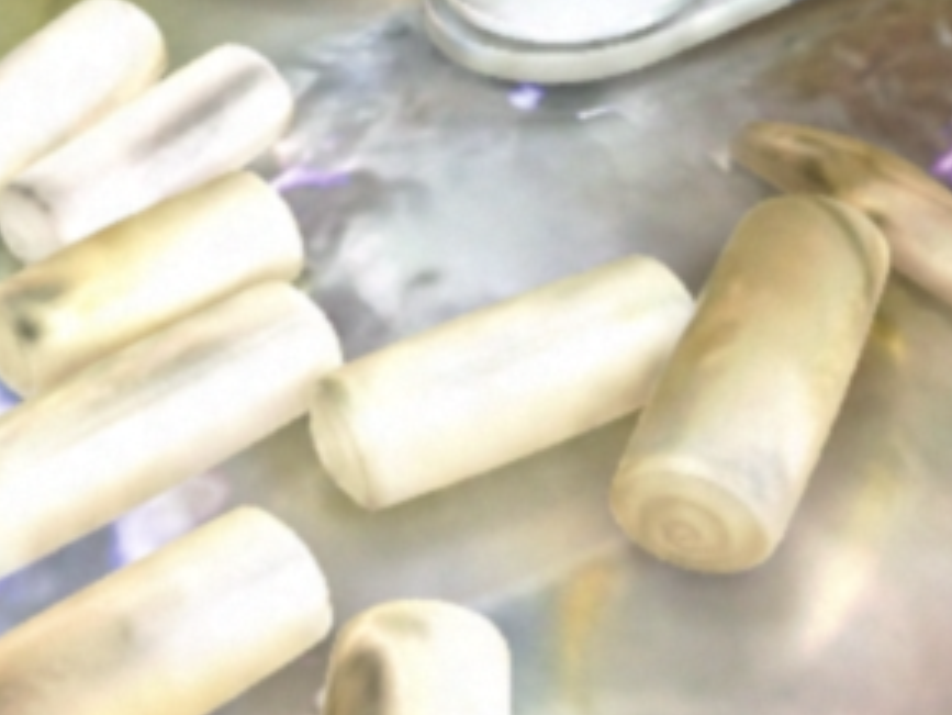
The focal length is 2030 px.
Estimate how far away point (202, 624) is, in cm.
75.2
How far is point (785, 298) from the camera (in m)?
0.820
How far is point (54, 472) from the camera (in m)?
0.826
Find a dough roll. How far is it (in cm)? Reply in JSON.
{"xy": [604, 331], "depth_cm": 83.1}
